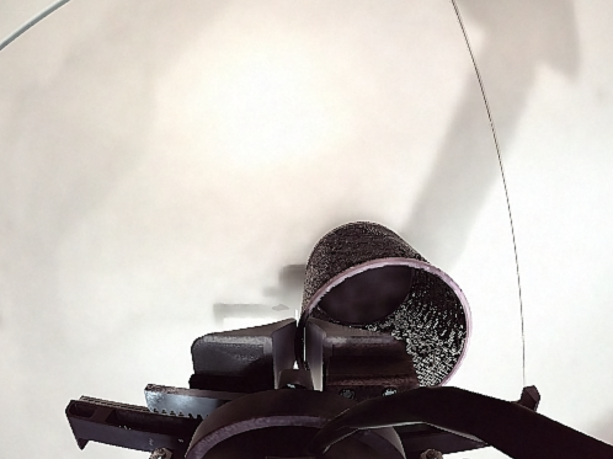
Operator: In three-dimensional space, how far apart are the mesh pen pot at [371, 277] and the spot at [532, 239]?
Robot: 137 mm
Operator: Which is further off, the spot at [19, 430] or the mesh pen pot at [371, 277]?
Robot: the spot at [19, 430]
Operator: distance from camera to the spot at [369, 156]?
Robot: 249 mm
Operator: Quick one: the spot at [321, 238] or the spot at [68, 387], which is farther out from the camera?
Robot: the spot at [68, 387]
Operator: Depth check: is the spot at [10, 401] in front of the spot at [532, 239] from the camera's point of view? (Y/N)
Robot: N
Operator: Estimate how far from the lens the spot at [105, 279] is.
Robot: 273 mm
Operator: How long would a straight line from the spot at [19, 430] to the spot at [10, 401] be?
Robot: 51 mm
